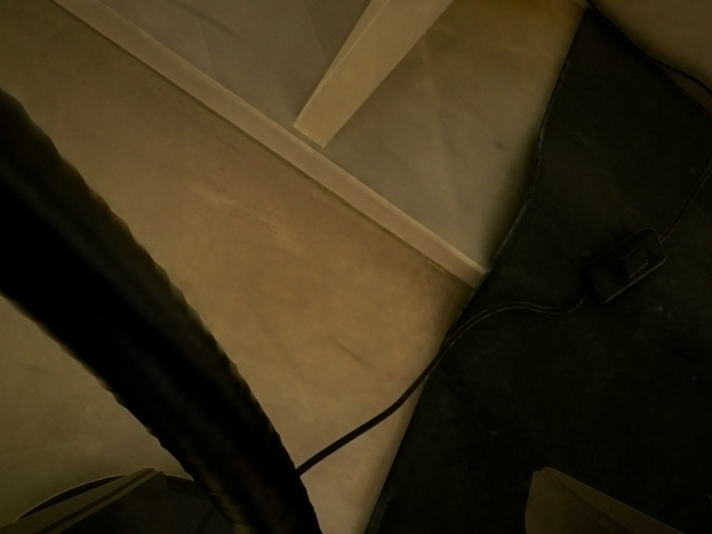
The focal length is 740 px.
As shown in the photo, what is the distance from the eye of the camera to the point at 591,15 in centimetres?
47.4

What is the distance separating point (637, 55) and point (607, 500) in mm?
463

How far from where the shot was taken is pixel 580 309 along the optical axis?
0.363 metres

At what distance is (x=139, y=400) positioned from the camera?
1.80 inches

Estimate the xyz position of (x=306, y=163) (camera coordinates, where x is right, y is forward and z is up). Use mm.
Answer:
(-22, 337, 47)

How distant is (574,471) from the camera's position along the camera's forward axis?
1.149ft

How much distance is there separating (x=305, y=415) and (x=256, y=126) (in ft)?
0.420

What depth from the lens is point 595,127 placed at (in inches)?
17.00

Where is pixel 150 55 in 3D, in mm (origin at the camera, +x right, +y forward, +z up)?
(-87, 318, 90)

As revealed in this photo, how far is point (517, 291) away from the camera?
35.3cm

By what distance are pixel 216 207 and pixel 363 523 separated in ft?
0.470

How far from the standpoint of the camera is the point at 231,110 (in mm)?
327

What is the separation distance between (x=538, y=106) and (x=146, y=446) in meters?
0.282

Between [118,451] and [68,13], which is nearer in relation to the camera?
[118,451]

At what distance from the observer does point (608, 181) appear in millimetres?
416

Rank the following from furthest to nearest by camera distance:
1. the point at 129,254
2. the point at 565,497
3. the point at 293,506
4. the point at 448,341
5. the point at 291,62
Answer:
the point at 291,62
the point at 448,341
the point at 565,497
the point at 293,506
the point at 129,254

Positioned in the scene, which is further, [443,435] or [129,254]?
[443,435]
